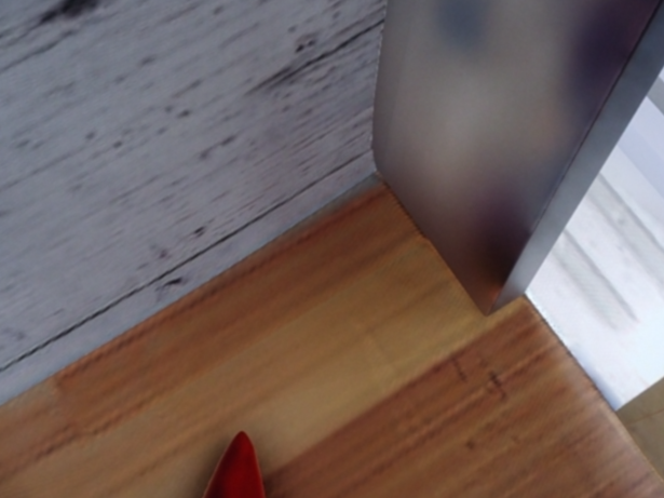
So how far away from us is the point at (424,467) in this picture?
Answer: Around 18.4 cm.
what depth is the point at (371,231) at
Answer: Around 20.6 cm.
what is distance of the point at (32,428) to the camera
Answer: Around 18.4 cm.
distance from camera to the point at (11,416)?
Answer: Around 18.5 cm.
Range to the point at (310,488)?
Answer: Around 18.1 cm.
What's the depth to the point at (202,384)?
Answer: Around 18.9 cm.
Compute the depth of the point at (462,419) in camera coordinates.
Answer: Around 18.8 cm.
dist the point at (202,384) to the point at (310,488)?
Answer: Around 3.6 cm.
